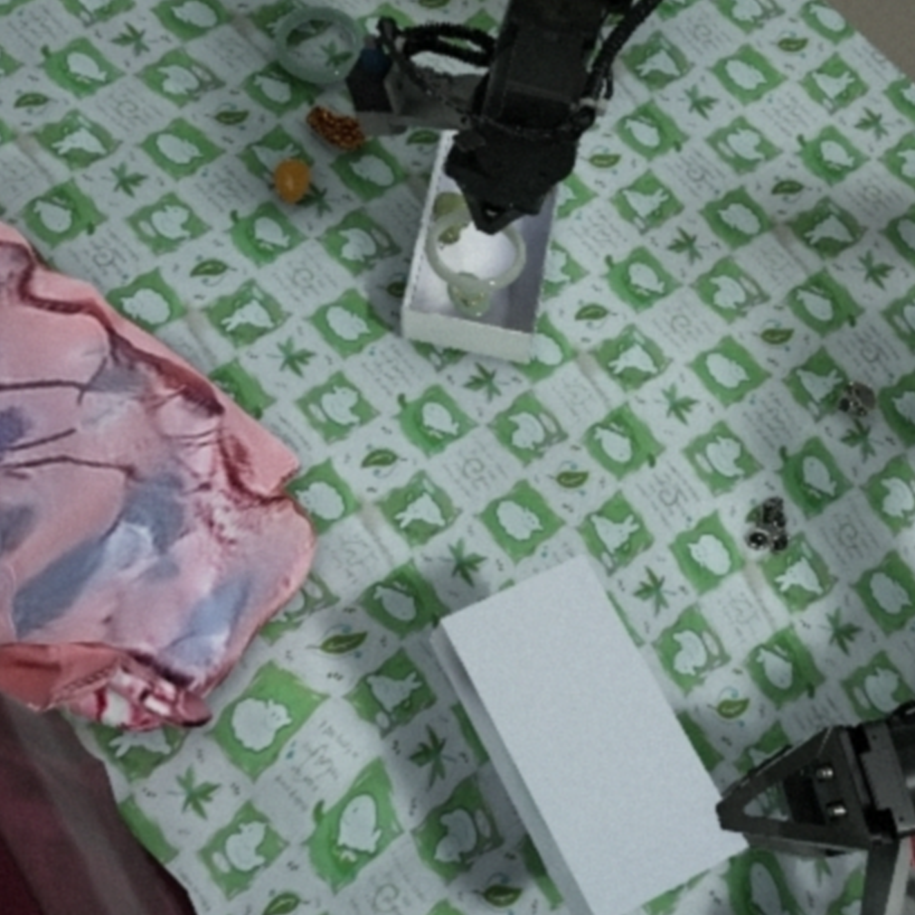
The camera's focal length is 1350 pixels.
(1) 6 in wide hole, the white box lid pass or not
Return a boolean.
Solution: true
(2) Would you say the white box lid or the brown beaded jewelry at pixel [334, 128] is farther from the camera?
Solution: the brown beaded jewelry
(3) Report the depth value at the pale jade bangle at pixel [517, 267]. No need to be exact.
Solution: approximately 36 in
